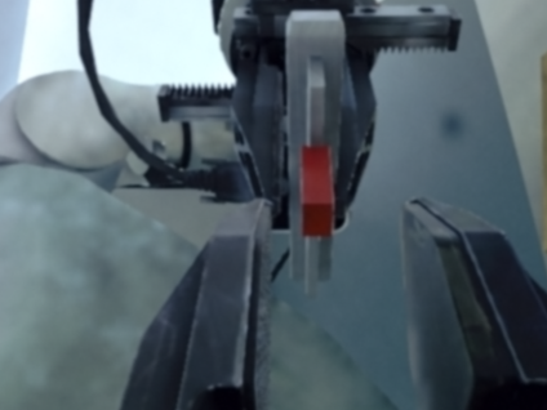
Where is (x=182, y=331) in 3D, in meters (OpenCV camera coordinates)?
(-0.012, 0.016, 0.068)

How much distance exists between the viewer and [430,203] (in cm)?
9.6

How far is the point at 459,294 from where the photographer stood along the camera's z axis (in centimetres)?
6.4

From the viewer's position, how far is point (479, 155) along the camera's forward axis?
185.5 cm

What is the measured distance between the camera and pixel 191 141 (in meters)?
0.354

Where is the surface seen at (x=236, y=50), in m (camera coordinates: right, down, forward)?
(-0.014, -0.059, 0.204)

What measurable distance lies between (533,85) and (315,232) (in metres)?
0.317

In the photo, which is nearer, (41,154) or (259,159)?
(259,159)

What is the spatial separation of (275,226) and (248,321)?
17.5 centimetres

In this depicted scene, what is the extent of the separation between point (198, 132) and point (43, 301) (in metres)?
0.167

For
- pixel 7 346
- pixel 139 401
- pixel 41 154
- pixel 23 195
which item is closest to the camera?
pixel 139 401

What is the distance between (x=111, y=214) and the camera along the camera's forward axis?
10.38 inches

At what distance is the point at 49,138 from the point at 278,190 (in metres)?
0.199

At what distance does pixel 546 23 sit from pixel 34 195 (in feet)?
1.154

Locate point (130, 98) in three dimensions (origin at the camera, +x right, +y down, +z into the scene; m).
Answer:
(-0.088, -0.066, 0.332)

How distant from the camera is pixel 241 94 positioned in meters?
0.164

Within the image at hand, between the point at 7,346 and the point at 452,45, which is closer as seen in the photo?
the point at 452,45

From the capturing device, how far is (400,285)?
2002 millimetres

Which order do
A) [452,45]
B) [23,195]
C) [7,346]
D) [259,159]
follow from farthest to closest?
1. [23,195]
2. [7,346]
3. [452,45]
4. [259,159]

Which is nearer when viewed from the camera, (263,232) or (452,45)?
(263,232)

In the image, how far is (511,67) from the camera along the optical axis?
393 mm

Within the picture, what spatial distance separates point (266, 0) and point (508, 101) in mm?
268

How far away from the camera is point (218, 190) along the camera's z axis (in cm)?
24.7
